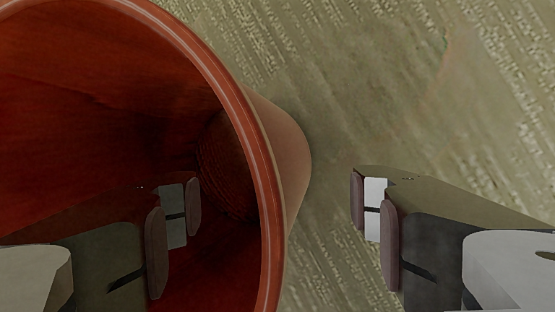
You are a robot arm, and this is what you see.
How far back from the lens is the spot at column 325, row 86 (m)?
0.438 metres
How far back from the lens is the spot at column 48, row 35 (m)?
0.223 metres
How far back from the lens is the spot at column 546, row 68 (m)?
0.358 metres
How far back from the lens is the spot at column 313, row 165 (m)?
0.456 metres
